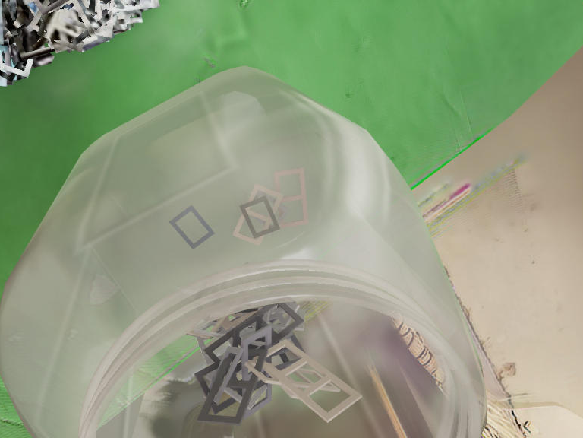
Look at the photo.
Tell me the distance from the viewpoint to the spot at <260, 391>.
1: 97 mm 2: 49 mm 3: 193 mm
3

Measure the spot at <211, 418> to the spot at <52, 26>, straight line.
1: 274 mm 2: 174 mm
2

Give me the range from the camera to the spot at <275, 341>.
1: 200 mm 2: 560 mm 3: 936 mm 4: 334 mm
1

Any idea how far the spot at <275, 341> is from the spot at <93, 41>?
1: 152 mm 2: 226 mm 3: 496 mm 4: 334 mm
1

